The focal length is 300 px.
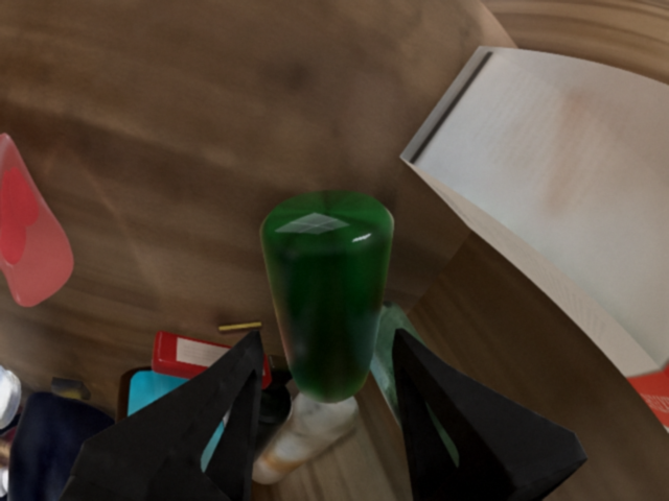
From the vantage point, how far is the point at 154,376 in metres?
0.132

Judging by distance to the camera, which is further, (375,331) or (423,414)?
(375,331)

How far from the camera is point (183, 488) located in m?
0.038

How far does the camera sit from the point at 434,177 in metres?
0.096

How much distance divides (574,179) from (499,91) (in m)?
0.045

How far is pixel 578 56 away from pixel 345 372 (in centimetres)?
22.2

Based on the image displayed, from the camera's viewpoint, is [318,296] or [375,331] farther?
[375,331]

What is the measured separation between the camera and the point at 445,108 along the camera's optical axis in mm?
100

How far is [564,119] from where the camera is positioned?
6.0 cm

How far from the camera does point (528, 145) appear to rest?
0.227ft

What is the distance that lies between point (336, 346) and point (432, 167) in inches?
2.98

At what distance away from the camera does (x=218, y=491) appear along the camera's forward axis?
0.052 meters

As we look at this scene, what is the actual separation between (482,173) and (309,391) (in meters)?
0.128

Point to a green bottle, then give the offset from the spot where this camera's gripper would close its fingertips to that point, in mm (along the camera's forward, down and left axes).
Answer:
[309, 245], offset (-25, -36, 4)

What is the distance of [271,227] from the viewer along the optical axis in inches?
3.53

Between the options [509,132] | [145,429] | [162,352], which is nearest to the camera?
[145,429]

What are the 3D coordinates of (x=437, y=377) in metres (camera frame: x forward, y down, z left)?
(0.067, 0.032, -0.026)

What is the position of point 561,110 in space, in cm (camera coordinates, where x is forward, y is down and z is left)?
(6.1, -4.1, -6.6)
